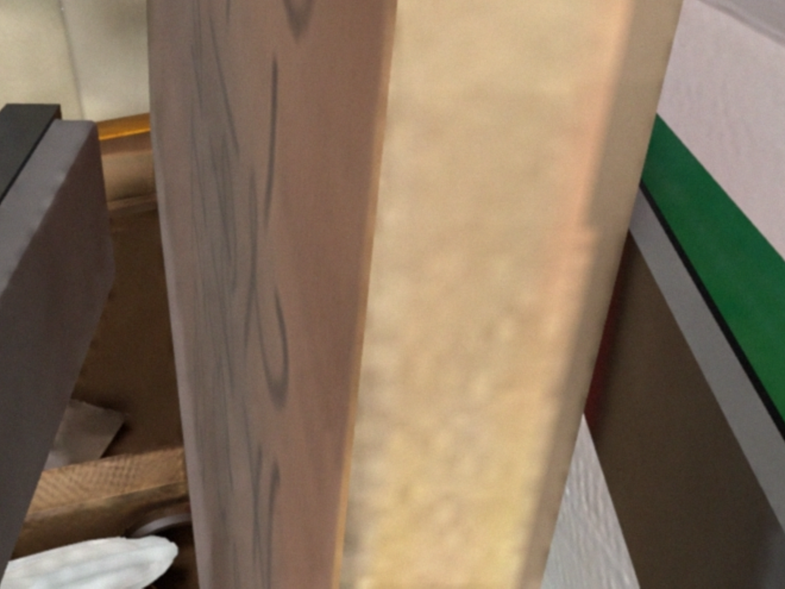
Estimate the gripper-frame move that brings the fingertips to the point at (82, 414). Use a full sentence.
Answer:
The hand-frame displacement from the fingertips to the point at (82, 414) is 0.128 meters to the left, 0.286 meters down and 0.310 meters forward.
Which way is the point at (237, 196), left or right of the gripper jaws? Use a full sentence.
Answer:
For alignment with the point at (237, 196), the direction of travel is left.
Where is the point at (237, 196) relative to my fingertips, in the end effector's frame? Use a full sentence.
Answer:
The fingertips will meet the point at (237, 196) after a gripper-frame move of 0.011 meters to the left, 0.017 meters down and 0.034 meters forward.
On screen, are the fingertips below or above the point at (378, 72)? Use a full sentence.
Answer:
In the picture, the fingertips are below the point at (378, 72).
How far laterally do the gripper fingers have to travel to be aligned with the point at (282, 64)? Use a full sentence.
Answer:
The lateral move that lines the hand up with the point at (282, 64) is 0.004 meters to the left.
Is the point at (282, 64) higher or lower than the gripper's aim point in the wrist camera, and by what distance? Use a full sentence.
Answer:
In the end effector frame, the vertical misalignment between the approach axis and the point at (282, 64) is 0.008 meters up.
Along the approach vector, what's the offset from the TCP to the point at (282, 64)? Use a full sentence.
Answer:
The forward offset of the point at (282, 64) from the gripper's fingertips along the tool axis is 0.008 meters.
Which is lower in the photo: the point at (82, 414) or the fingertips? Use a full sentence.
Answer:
The point at (82, 414) is lower in the photo.
